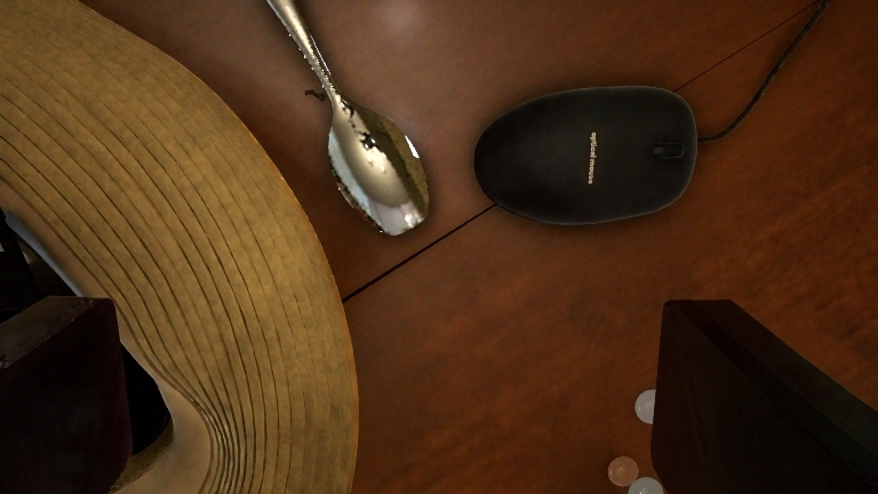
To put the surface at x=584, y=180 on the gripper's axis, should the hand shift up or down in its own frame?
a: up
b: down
b: down
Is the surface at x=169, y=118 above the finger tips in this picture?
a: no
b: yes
b: yes
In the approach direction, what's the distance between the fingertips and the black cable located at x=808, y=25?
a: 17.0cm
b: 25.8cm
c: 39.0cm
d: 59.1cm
b: 25.8cm
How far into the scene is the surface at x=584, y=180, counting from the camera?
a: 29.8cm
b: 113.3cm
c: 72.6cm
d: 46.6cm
a: 29.8cm
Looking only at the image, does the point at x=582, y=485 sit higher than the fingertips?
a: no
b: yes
a: no
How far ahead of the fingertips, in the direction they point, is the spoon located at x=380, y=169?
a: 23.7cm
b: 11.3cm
a: 23.7cm
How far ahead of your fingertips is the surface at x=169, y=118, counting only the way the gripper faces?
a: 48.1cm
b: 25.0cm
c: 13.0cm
c: 13.0cm
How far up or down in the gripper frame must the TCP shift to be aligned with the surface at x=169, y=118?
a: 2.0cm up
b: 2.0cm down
a: 2.0cm up
